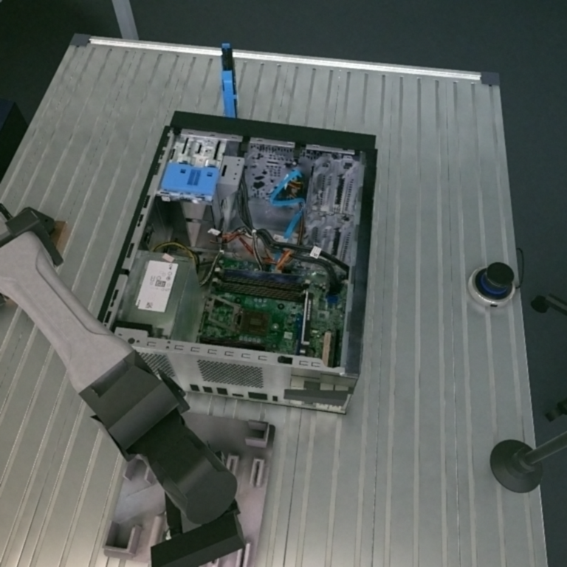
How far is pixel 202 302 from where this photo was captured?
2.993 ft

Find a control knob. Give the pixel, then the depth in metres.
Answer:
[499,282], 0.906 metres

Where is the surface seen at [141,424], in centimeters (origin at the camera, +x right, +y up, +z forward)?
(-13.5, -13.5, 51.4)

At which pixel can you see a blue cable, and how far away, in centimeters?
(298, 175), 82.1 centimeters

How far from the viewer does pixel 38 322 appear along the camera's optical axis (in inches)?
21.08

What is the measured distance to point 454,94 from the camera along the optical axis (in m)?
1.21

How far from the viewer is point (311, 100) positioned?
3.940 ft

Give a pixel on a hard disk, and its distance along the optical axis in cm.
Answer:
[226, 66], 102.6 cm

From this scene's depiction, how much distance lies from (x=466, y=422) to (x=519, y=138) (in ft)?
5.51

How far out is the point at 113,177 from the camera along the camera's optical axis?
108.0 centimetres

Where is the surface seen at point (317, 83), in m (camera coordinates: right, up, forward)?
(0.076, 0.451, 1.220)

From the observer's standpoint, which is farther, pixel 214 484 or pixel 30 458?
pixel 30 458

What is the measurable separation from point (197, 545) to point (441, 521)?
1.311 feet

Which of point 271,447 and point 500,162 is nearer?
point 271,447

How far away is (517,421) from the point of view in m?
0.84

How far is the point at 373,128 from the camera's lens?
115.4 centimetres

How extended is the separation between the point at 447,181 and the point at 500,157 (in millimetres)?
136

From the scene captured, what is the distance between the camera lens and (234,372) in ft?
2.48

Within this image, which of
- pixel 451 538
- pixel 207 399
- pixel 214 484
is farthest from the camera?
pixel 207 399

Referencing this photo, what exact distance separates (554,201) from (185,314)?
1708 mm
